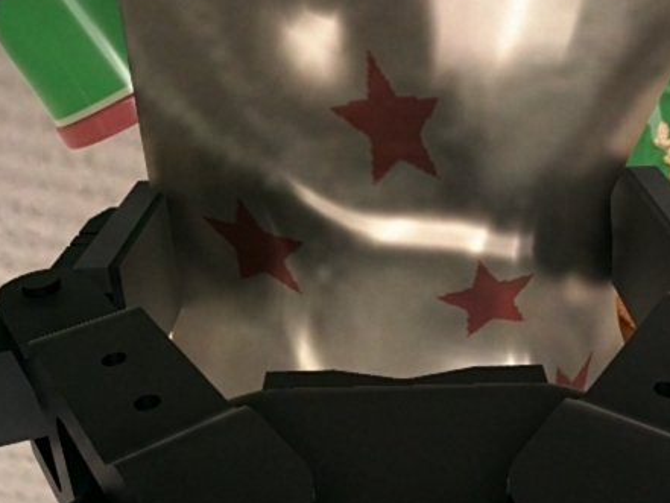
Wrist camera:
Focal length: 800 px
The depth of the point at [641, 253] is 12.7 centimeters.
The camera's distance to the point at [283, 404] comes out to 8.4 centimeters.
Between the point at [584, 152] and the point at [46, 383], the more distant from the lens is the point at [584, 152].
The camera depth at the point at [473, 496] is 7.1 centimeters.
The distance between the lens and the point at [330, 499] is 7.2 centimeters.
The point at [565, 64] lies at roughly 11.2 centimeters from the camera.
